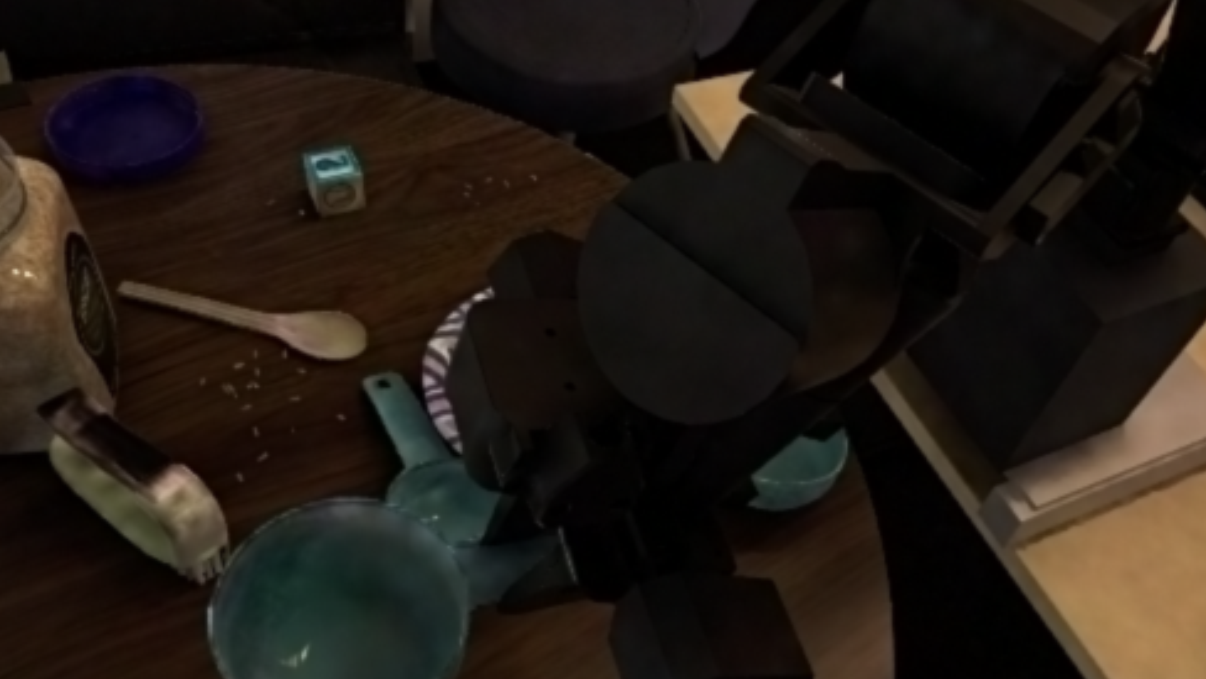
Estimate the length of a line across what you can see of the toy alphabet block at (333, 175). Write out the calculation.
Physical span ≈ 4.1 cm
Edges: (328, 148), (341, 212)
Span in pixels = sqrt((341 - 328)^2 + (212 - 148)^2) = 65 px
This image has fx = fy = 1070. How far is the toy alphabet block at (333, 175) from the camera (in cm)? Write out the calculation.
Depth = focal length * physical span / span in pixels = 1070 * 4.1 / 65 = 67.5 cm
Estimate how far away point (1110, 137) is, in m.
0.266
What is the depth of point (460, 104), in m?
0.784
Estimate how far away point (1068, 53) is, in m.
0.254
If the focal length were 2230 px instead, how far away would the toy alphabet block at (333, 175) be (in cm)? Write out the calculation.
Depth = focal length * physical span / span in pixels = 2230 * 4.1 / 65 = 140.7 cm
